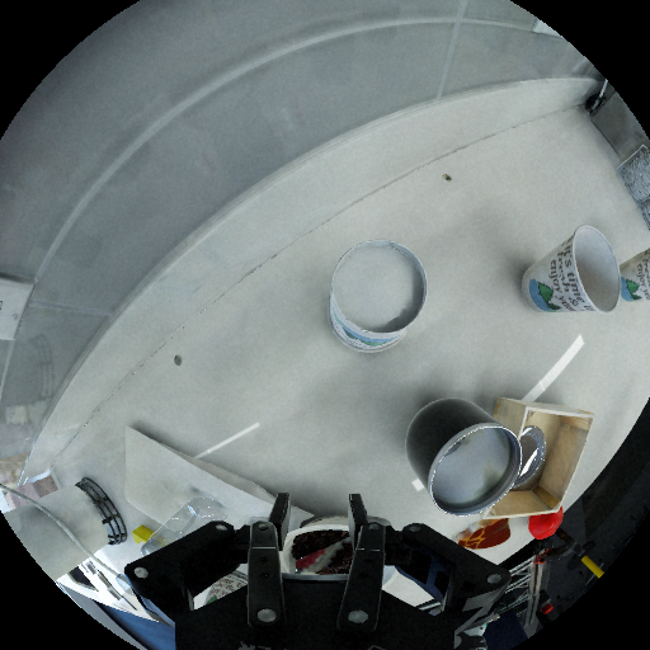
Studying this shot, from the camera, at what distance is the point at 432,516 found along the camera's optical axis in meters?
0.25

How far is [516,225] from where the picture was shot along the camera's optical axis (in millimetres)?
259

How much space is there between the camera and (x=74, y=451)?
325 millimetres

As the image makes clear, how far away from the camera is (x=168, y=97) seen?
0.08 m

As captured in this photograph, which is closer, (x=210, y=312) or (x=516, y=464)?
(x=516, y=464)

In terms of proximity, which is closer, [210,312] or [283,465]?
[283,465]

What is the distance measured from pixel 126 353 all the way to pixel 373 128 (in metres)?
0.38

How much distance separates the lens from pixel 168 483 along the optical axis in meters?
0.28

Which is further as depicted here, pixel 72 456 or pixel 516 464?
pixel 72 456

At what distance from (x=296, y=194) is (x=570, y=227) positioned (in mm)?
406

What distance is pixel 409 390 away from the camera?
0.26m

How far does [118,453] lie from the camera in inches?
12.05

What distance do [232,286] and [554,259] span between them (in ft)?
1.18

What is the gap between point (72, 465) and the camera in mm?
326

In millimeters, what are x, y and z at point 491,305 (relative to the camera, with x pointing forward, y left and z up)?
(259, -196, 23)

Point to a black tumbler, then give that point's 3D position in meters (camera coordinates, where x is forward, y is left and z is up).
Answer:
(456, 447), at (0.241, -0.148, -0.138)

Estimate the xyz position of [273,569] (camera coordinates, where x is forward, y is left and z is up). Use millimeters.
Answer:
(60, 18, -85)

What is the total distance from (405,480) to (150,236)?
356 millimetres
